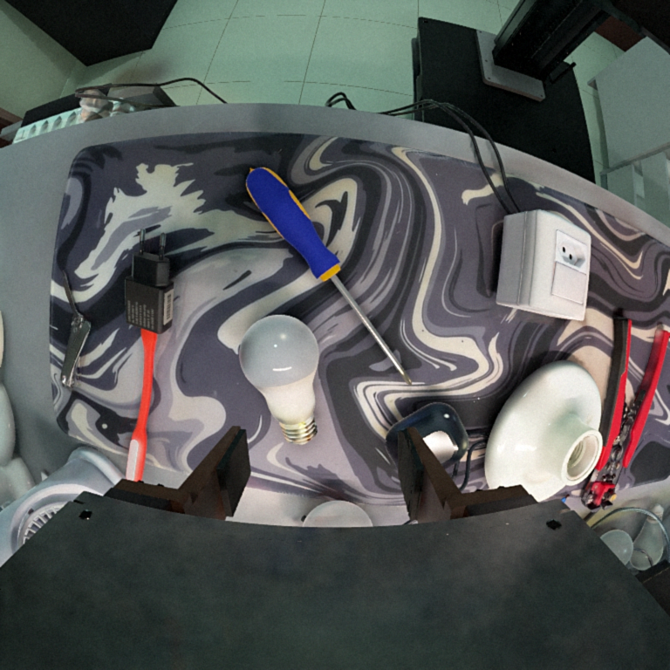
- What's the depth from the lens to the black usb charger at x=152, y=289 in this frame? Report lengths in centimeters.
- around 20.4 cm
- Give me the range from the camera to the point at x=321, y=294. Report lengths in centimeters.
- around 23.5 cm
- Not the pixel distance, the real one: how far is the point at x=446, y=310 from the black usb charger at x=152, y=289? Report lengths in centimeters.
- around 21.6 cm
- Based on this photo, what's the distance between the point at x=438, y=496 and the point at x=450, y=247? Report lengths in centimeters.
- around 18.9 cm
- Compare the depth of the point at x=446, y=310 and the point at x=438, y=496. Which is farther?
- the point at x=446, y=310
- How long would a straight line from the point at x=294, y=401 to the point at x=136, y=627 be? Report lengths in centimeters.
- around 17.4 cm
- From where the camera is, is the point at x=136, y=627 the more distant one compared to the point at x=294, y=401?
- no
